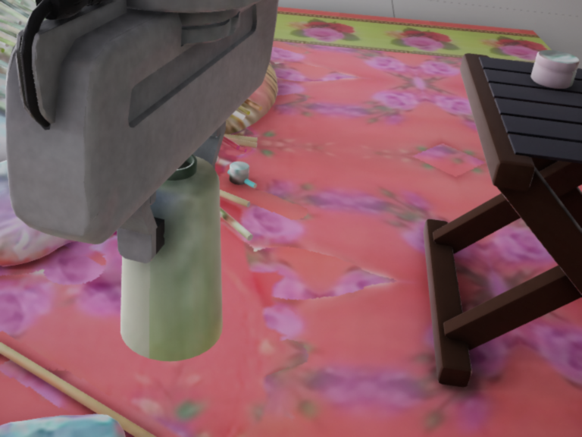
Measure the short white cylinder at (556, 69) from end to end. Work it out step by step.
Real span ~ 4.0 cm
Opposite edges: (534, 63), (575, 75)
Apparent span = sqrt((575 - 534)**2 + (75 - 63)**2) = 43 px
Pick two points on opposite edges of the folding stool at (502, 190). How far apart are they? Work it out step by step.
Real span ~ 28.4 cm
Opposite edges: (502, 59), (502, 334)
Apparent span = 334 - 59 = 275 px
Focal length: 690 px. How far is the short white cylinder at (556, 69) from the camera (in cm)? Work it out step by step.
Distance = focal length * real span / apparent span = 690 * 4.0 / 43 = 64.2 cm
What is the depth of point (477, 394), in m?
0.648
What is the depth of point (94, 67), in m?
0.225
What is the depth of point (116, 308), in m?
0.707
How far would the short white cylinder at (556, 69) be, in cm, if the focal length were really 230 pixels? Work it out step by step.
Distance = focal length * real span / apparent span = 230 * 4.0 / 43 = 21.4 cm
